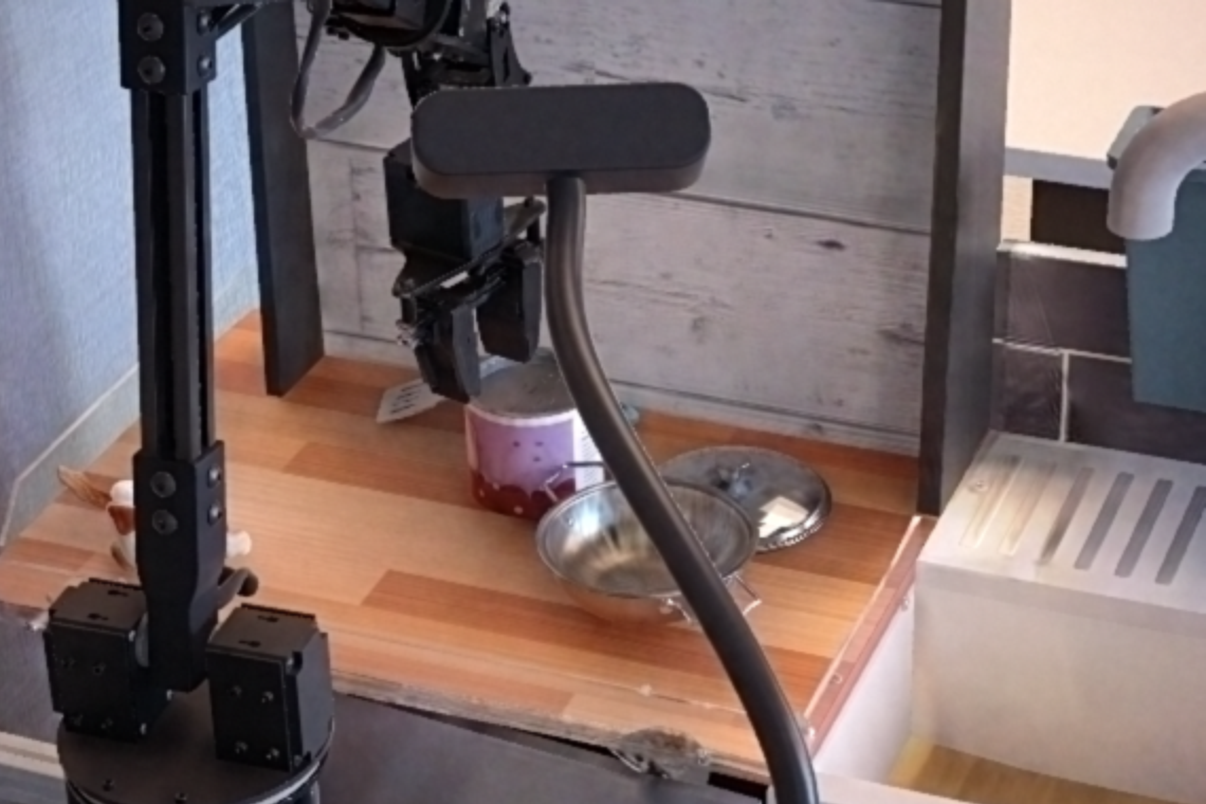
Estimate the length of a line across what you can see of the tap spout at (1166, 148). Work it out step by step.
Physical span: about 6.4 cm
Endpoints: (1124, 236), (1193, 95)
Apparent span = sqrt((1193 - 1124)^2 + (236 - 95)^2) = 157 px
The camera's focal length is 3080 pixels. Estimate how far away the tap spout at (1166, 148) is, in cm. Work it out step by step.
Depth = focal length * physical span / apparent span = 3080 * 6.4 / 157 = 125.6 cm
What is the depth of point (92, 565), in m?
1.383
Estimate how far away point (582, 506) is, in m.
1.361
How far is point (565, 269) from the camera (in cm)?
89.6
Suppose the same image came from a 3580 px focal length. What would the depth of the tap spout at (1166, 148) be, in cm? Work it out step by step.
Depth = focal length * physical span / apparent span = 3580 * 6.4 / 157 = 145.9 cm
